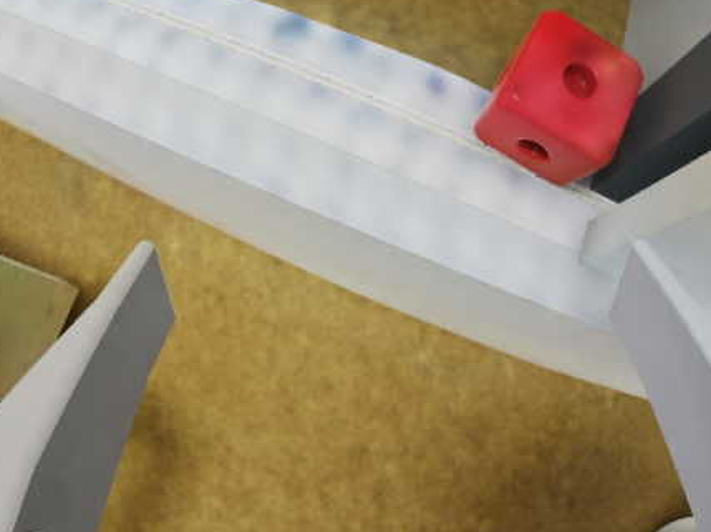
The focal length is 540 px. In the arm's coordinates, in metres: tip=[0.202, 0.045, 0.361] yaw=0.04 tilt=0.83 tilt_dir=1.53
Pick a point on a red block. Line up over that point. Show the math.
Red block: pixel (584, 115)
Going straight down, the gripper lands at: (340, 333)
Gap right in the picture ≈ 0.055 m
Gap up in the picture ≈ 0.047 m
Picture right, in the arm's axes = (cos(yaw), sin(yaw)) = (cos(0.04), sin(0.04)) = (0.999, 0.040)
Picture up, in the arm's axes = (-sin(yaw), cos(yaw)) = (-0.040, 0.999)
Move = gap right × picture right + gap up × picture up = 0.055 × (0.999, 0.040) + 0.047 × (-0.040, 0.999) = (0.053, 0.049) m
Target = tip + move = (0.202, 0.045) + (0.053, 0.049) = (0.255, 0.094) m
Distance to move = √(0.053² + 0.049²) = 0.072 m
Lined up to begin with (within 0.02 m)? 0.072 ≥ 0.02, so no
